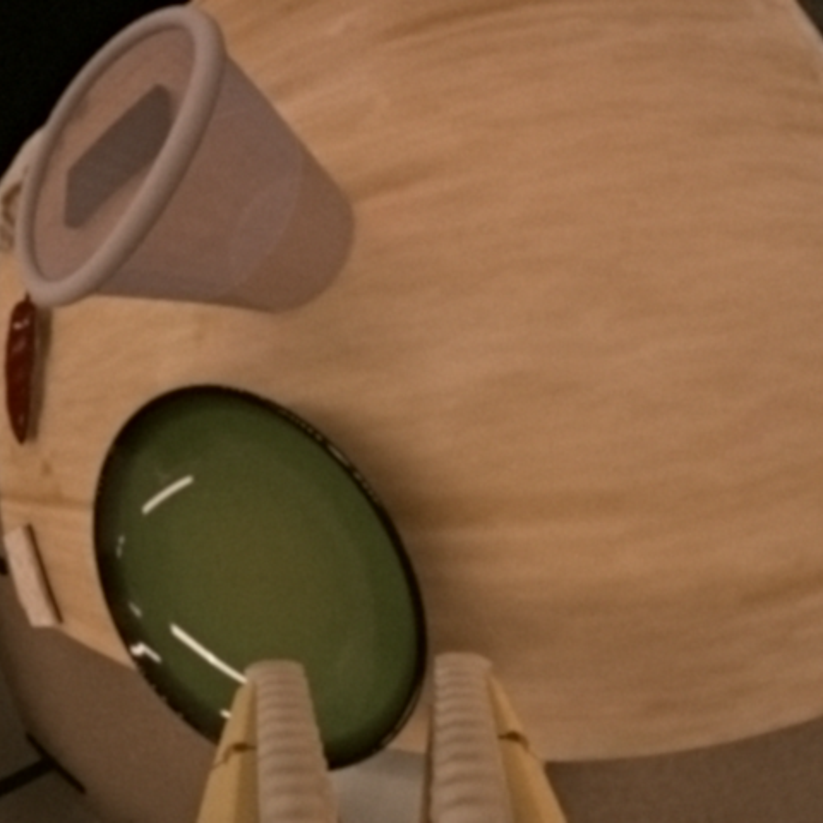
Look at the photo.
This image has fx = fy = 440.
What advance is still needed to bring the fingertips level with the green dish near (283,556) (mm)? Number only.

92

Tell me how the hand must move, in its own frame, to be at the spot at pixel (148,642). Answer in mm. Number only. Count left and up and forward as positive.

128, -55, 108

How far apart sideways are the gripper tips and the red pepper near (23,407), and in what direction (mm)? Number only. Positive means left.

292

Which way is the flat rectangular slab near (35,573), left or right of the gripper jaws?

left

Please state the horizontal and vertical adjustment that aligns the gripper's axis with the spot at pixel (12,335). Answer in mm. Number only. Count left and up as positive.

297, 151

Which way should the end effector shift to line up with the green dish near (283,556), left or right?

left

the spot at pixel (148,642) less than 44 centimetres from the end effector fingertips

yes

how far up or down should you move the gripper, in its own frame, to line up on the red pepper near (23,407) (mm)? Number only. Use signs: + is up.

88

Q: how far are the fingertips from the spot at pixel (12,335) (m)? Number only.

0.381

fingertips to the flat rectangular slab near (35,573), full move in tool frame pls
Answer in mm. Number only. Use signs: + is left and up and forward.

311, -73, 214

